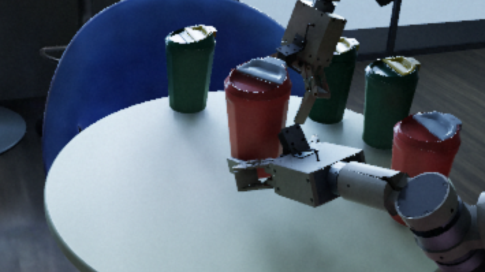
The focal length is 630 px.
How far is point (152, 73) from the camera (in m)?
1.450
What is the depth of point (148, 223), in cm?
80.8
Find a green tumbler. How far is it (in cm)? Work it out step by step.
Position in the image: (194, 84)
Endpoints: (166, 77), (210, 78)
Span in the image = √((210 - 166)² + (78 - 77)²) = 44 px
Actual span ≈ 7.5 cm
Depth = focal length · actual span / span in the image = 630 · 7.5 / 44 = 107.4 cm
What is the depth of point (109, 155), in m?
0.958
